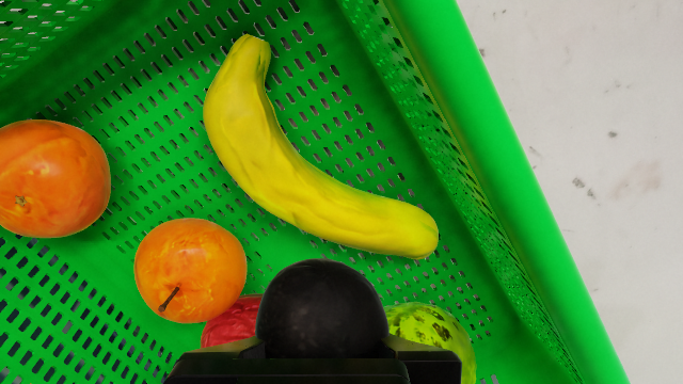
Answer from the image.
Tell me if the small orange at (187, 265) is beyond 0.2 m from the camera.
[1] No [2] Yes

[2] Yes

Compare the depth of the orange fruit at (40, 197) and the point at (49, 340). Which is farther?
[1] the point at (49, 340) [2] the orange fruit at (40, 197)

[1] the point at (49, 340)

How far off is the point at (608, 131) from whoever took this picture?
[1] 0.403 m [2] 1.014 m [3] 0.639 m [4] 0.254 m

[4] 0.254 m

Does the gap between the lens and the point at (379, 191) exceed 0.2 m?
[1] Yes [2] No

[1] Yes

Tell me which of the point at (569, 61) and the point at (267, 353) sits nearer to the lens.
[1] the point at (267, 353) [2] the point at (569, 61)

[1] the point at (267, 353)

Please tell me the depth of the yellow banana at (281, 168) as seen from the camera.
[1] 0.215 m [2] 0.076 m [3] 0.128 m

[1] 0.215 m

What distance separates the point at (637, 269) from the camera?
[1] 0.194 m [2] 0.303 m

[2] 0.303 m

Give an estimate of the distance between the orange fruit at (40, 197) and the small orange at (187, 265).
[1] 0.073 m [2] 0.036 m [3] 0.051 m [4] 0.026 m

[1] 0.073 m

